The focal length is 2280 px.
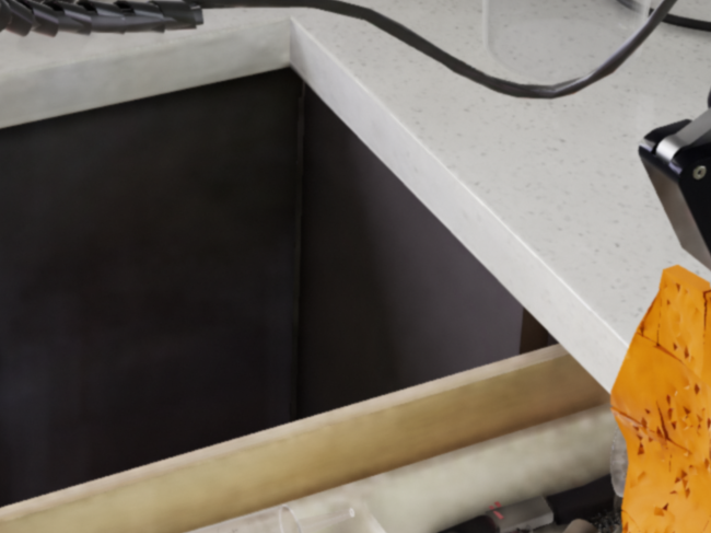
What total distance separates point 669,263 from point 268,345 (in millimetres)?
449

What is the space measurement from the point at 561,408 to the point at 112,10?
0.584 metres

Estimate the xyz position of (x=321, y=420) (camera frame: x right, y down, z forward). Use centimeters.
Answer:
(-1.8, 8.2, 121.8)

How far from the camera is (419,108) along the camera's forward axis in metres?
1.353

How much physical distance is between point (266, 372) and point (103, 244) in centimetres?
18.5

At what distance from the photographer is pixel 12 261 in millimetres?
1464

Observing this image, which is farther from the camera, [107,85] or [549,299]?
[107,85]

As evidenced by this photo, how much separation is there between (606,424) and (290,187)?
13.25 inches

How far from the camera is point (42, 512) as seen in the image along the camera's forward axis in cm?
115.3

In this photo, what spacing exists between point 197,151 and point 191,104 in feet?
0.119

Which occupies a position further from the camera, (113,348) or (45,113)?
(113,348)

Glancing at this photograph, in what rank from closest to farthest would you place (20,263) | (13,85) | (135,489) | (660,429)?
(660,429), (135,489), (13,85), (20,263)

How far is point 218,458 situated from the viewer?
1.190 m

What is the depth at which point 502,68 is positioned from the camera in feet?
4.588

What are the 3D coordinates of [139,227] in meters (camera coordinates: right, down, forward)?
(-0.142, -0.026, 1.497)

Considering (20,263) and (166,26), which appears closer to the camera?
(166,26)

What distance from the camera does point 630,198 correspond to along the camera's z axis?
4.192 ft

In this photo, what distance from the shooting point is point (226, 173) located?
4.948 feet

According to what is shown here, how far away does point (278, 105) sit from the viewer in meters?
1.499

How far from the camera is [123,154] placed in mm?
1461

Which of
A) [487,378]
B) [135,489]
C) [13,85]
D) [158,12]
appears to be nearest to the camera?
[158,12]

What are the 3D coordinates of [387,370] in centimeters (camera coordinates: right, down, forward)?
(2.1, 6.8, 148.6)

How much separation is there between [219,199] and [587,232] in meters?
0.348
